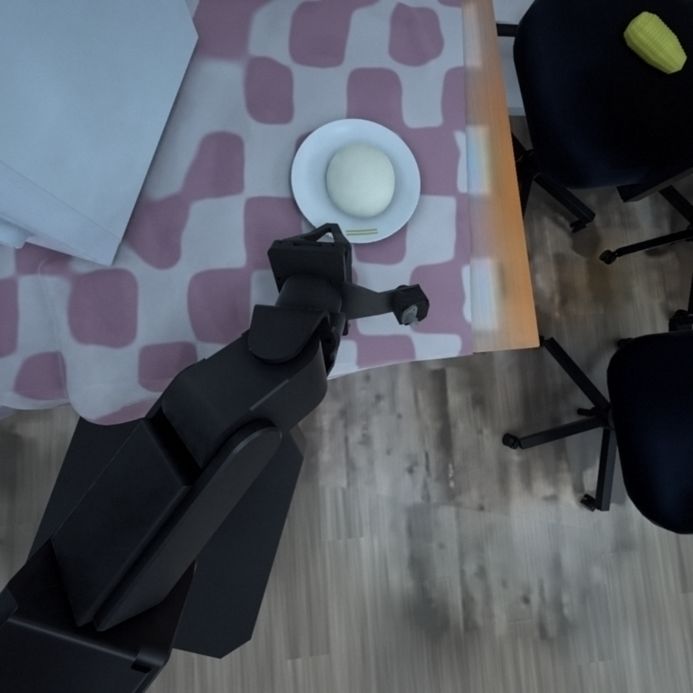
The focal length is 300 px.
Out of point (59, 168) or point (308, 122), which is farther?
point (308, 122)

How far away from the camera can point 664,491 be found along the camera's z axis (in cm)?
72.3

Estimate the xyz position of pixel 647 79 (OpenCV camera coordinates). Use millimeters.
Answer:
(720, -638, 723)

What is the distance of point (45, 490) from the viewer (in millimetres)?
1011

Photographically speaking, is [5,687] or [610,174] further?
[610,174]

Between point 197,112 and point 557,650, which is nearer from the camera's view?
point 197,112

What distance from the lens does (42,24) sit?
0.699 ft

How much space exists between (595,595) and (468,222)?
1.54m

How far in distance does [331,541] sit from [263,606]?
0.31 metres

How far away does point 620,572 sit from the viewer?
1152mm

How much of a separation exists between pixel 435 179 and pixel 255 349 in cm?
34.3

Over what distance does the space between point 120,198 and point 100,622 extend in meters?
0.36

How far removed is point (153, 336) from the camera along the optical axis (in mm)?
351

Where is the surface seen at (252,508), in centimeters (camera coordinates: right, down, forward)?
(-25.5, 44.2, 82.5)

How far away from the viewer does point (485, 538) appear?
1120 millimetres

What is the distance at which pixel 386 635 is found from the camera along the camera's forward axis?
1064mm

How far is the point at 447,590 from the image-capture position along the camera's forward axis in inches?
43.05
